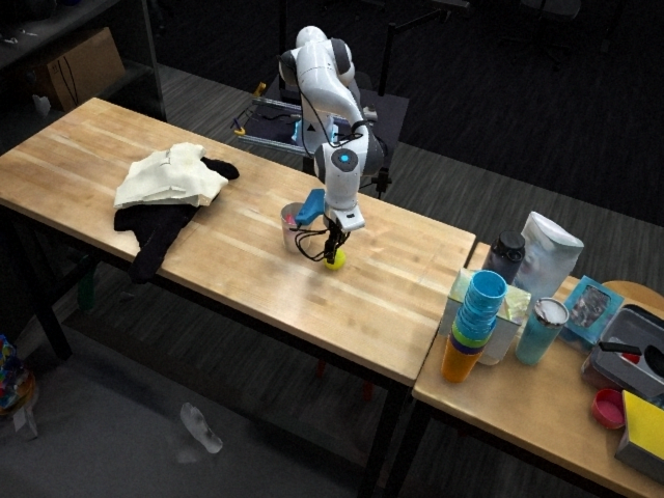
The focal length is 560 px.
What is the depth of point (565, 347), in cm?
150.3
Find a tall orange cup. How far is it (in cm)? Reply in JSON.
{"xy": [459, 369], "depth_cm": 134.1}
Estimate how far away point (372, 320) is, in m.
1.517
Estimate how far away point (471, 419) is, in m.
1.349
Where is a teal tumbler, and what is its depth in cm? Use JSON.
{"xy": [546, 309], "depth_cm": 134.8}
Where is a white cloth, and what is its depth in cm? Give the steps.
Position in the image: (167, 180)
Edges: (125, 176), (218, 174)
Apparent size = sqrt((218 - 125)^2 + (176 - 174)^2) = 93 px
Actual size ≈ 30.4 cm
Depth = focal length * actual size / apparent size = 560 * 30.4 / 93 = 183.1 cm
